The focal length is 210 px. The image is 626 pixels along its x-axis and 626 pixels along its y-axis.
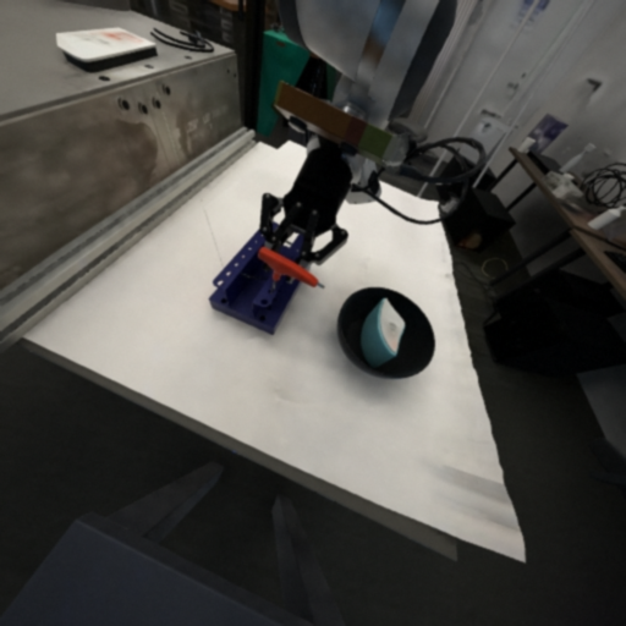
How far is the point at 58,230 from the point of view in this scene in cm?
31.7

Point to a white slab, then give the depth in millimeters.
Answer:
(126, 47), 376 millimeters

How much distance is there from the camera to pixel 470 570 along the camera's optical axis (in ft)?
2.957

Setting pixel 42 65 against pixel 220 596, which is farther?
pixel 42 65

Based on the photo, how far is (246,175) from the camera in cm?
60.2

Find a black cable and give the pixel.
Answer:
[191, 37]

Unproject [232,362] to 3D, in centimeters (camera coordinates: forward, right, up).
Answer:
(33.2, -12.9, -8.0)

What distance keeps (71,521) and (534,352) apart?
242.0 centimetres

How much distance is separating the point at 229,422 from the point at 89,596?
203 mm

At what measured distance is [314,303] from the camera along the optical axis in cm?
42.4

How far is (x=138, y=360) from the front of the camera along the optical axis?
1.004 feet

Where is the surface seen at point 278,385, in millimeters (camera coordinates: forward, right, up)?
(329, -56, -116)

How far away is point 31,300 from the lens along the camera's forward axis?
11.22 inches

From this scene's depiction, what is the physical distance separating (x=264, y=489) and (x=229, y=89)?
1440 mm

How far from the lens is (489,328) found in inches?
63.44

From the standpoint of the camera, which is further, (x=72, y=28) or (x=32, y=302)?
(x=72, y=28)

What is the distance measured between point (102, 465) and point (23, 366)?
1.977ft

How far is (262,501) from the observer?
87.2 cm

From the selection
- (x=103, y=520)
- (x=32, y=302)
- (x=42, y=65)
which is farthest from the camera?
(x=42, y=65)
